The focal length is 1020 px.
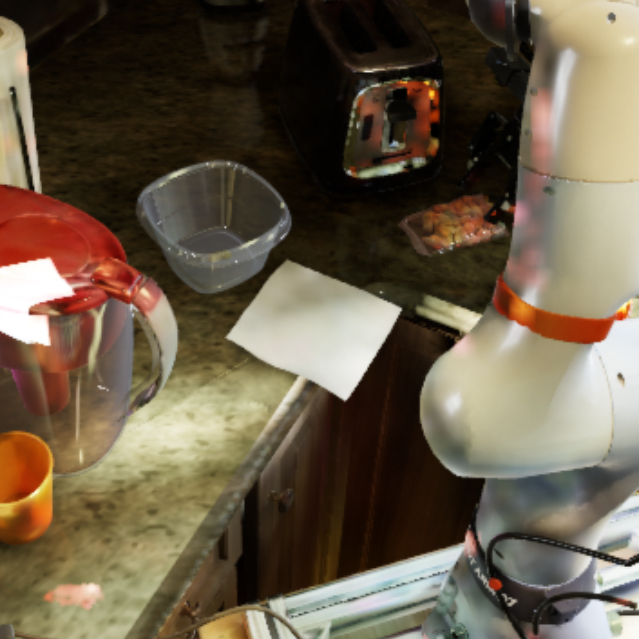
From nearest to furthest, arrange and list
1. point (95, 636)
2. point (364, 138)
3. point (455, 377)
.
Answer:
point (455, 377)
point (95, 636)
point (364, 138)

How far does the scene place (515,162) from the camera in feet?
4.114

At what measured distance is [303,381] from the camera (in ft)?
3.755

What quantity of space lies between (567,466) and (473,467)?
76 millimetres

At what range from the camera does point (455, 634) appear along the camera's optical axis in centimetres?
98.2

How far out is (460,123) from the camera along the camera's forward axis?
1.487 meters

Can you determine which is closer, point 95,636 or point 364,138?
point 95,636

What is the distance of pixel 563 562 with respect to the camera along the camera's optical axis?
879 mm

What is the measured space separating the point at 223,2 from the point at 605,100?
110.6 cm

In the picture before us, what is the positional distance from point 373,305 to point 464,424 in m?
0.494

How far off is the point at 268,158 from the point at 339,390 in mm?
408

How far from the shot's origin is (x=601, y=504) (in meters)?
0.832

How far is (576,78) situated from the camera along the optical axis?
66.2 cm

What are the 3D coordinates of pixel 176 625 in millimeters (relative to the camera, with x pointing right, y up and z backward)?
(-151, -324, -1108)

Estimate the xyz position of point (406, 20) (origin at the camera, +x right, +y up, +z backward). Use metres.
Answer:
(0.115, 0.394, -1.330)

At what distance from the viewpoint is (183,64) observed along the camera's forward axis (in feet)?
5.101
